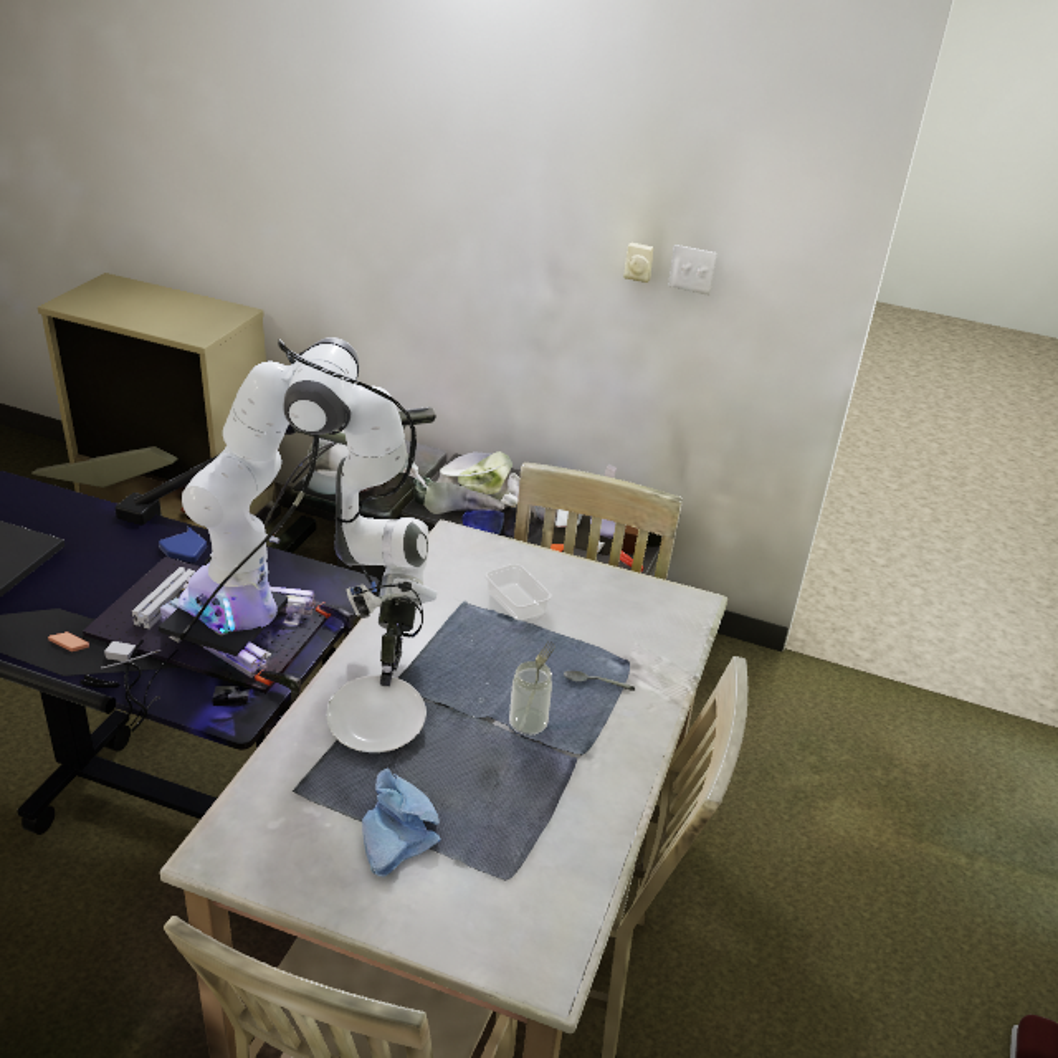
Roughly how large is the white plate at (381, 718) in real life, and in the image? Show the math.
Physical size ≈ 19.6 cm
Edges: (327, 713), (426, 713)
Size in the image = 426 - 327 = 99 px
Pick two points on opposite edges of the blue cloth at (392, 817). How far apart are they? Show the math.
Physical size ≈ 13.1 cm
Edges: (363, 836), (426, 796)
Size in the image = √((426 - 363)² + (836 - 796)²) = 75 px
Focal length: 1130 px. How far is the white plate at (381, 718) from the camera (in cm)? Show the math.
Distance = focal length × physical size / size in the image = 1130 × 19.6 / 99 = 223.7 cm
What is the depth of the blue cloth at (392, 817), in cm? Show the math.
Distance = focal length × physical size / size in the image = 1130 × 13.1 / 75 = 197.4 cm
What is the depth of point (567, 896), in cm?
196.3
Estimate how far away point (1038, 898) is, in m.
2.975
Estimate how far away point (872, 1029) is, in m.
2.627
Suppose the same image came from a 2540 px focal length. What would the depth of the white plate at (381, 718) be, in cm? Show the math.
Distance = focal length × physical size / size in the image = 2540 × 19.6 / 99 = 502.9 cm
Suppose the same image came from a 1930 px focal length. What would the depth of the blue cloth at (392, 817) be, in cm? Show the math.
Distance = focal length × physical size / size in the image = 1930 × 13.1 / 75 = 337.1 cm
